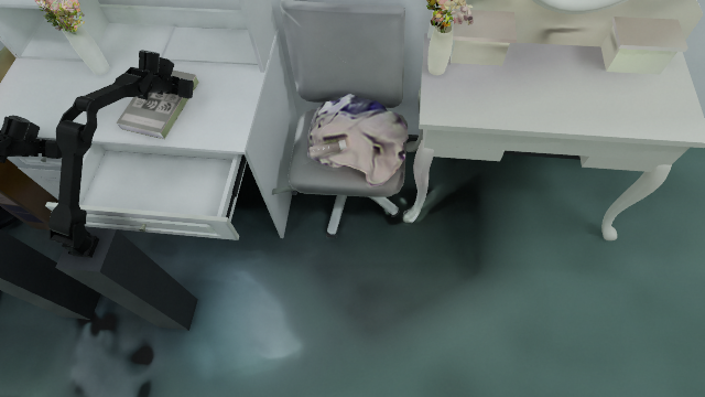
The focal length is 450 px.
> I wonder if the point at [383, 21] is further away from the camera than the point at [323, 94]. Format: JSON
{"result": false}
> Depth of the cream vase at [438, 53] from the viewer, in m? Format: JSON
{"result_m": 1.57}
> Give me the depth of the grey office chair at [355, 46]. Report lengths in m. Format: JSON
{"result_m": 1.77}
